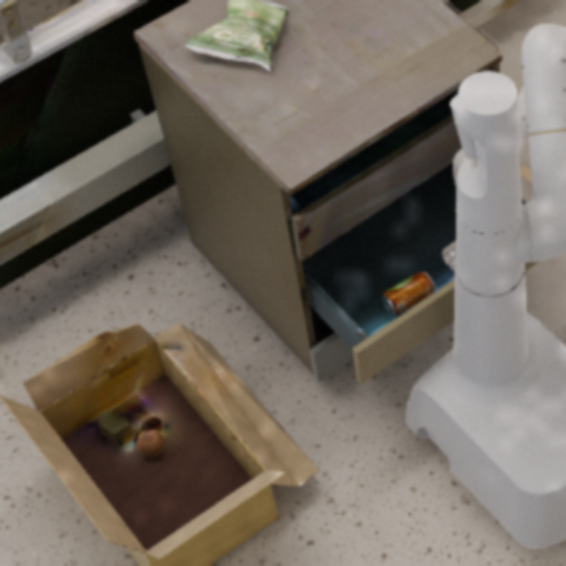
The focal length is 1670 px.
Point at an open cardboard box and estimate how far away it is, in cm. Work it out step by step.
Pixel: (213, 376)
Endpoints: (89, 341), (241, 543)
Apparent size = √((241 − 89)² + (543 − 341)²) = 253 px
Real size ≈ 61.6 cm
Distance from the camera = focal length × real size ÷ apparent size = 1670 × 61.6 ÷ 253 = 406.6 cm
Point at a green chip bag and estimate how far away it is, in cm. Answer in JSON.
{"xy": [258, 19], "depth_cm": 386.2}
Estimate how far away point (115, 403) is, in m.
4.24
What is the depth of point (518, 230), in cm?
357.0
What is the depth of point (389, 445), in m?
4.25
